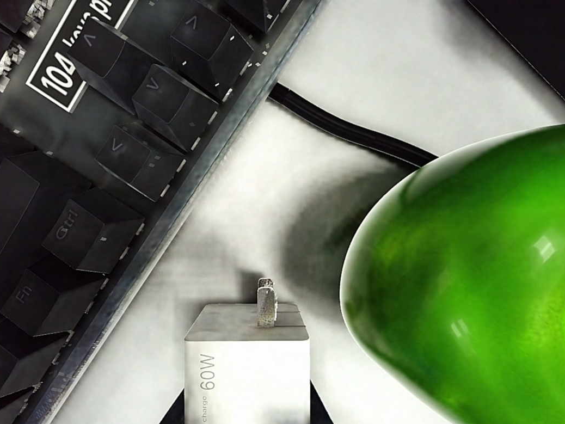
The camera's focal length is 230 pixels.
- lateral and vertical end effector move to the black cable @ (334, 124): right 4cm, up 10cm
- fingertips to the black cable @ (334, 124) along approach axis: 4cm
